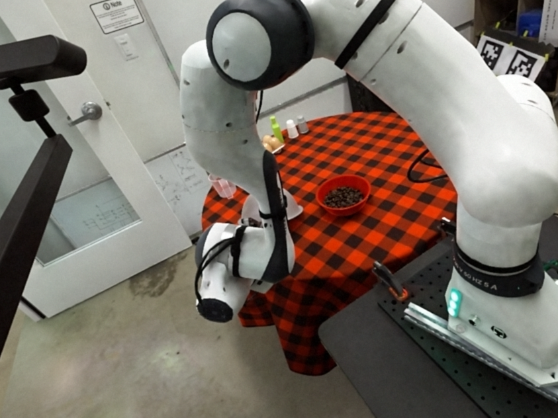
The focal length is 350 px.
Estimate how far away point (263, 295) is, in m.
1.074
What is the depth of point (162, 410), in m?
1.460
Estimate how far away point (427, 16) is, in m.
0.372
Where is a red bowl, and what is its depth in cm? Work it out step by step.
Position in the image: (362, 185)
Endpoints: (315, 195), (369, 195)
Size in the image = 369 - 315 = 54 px
Physical size: about 15.8 cm
Distance from the camera = focal length * physical size / size in the image = 350 * 15.8 / 54 = 102.4 cm
